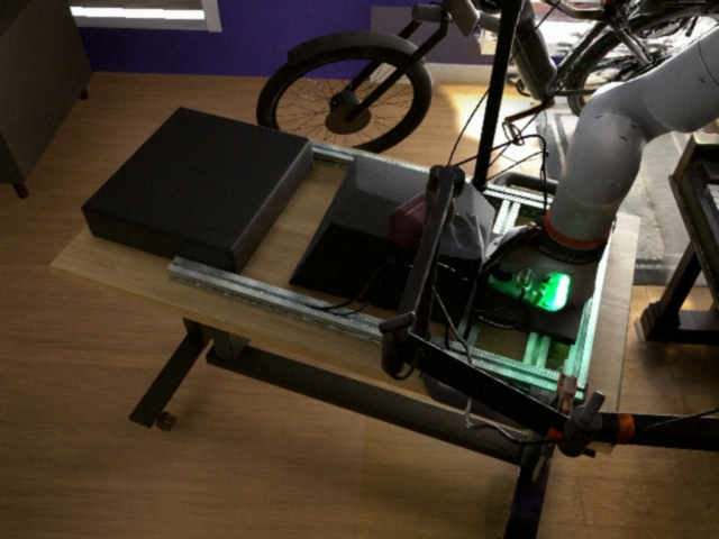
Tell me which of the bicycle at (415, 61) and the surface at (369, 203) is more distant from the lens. the bicycle at (415, 61)
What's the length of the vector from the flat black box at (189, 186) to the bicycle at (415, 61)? approx. 1.14 m
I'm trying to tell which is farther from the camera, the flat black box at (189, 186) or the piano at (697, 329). the piano
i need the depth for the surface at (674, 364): approx. 2.13 m
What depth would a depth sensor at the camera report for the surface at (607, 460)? approx. 1.91 m
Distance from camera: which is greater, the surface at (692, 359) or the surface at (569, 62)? the surface at (569, 62)
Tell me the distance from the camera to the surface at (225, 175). approx. 1.46 m
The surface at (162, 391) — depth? approx. 1.93 m
